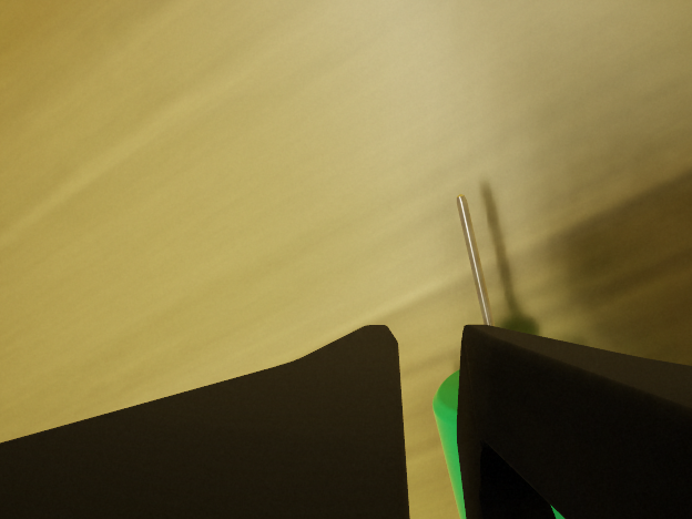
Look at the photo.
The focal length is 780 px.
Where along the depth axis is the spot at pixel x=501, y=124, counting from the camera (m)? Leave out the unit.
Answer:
0.154
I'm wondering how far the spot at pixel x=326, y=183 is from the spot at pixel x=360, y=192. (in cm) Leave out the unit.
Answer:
0.8
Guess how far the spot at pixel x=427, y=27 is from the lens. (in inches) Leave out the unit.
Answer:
6.0
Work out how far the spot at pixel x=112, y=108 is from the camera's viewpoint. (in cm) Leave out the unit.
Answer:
17.8
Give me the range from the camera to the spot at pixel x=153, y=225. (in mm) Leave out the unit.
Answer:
185
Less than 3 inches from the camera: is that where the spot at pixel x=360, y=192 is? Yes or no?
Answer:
No
